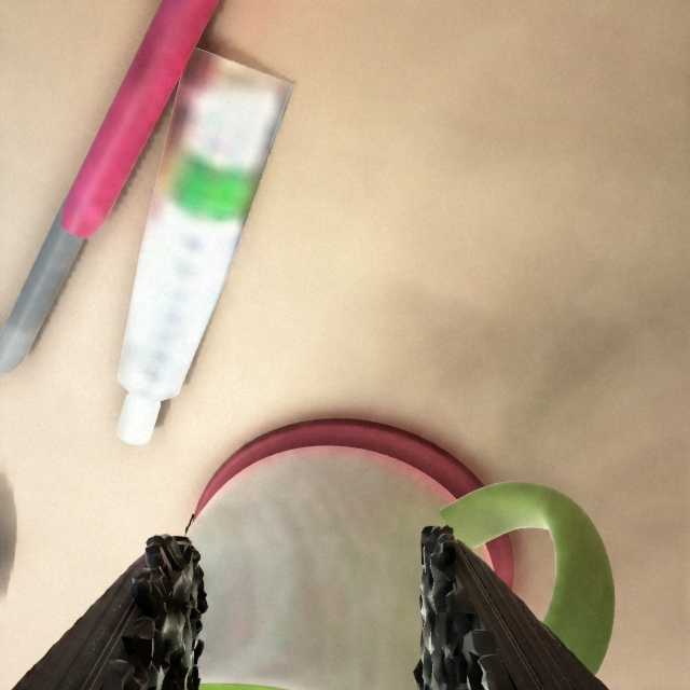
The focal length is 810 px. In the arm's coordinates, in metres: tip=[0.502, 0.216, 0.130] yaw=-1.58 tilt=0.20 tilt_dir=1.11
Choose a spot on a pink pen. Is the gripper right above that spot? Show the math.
Pink pen: at (106, 153)
Where the gripper would land: (388, 280)
Offset right in the picture ≈ -0.063 m
Offset up in the picture ≈ 0.028 m
Picture right, in the arm's axes = (cos(yaw), sin(yaw)) = (cos(-1.58), sin(-1.58)) = (-0.009, -1.000)
Picture up, in the arm's axes = (-sin(yaw), cos(yaw)) = (1.000, -0.009)
Move = offset right × picture right + offset up × picture up = -0.063 × (-0.009, -1.000) + 0.028 × (1.000, -0.009) = (0.029, 0.063) m
New position = tip + move = (0.502, 0.216) + (0.029, 0.063) = (0.531, 0.279) m
Length of the move = √(0.029² + 0.063²) = 0.069 m
Lined up (within 0.02 m)? 0.069 ≥ 0.02, so no
